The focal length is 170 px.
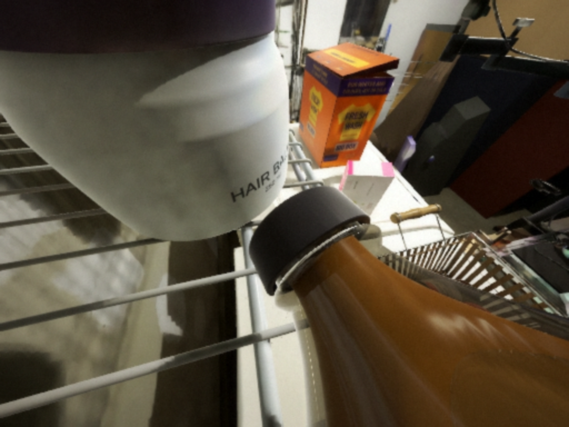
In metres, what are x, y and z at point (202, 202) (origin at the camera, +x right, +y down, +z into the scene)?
(-0.030, -0.004, 0.064)

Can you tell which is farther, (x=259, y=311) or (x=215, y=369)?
(x=215, y=369)

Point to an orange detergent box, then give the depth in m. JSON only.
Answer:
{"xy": [335, 122], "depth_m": 0.510}

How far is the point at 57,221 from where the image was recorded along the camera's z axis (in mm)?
249

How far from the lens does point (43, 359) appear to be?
0.685 feet

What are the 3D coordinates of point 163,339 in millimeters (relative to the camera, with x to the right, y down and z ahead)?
(-312, 326, 445)

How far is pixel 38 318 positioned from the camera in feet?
0.202

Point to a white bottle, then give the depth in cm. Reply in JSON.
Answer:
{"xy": [185, 148], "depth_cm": 4.8}

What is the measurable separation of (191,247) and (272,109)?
81.1 cm

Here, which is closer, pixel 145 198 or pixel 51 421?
pixel 145 198

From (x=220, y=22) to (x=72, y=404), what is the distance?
44.3 centimetres

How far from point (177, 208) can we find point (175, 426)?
68.9 centimetres

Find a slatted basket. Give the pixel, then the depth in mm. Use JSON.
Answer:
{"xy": [415, 215], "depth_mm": 329}

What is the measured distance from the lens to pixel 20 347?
19.1 centimetres

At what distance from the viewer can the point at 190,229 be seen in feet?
0.239

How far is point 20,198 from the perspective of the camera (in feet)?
0.699

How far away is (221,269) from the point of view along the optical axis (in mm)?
1135

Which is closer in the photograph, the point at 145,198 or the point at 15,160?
the point at 145,198

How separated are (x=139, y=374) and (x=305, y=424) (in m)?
0.238

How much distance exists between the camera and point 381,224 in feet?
1.594
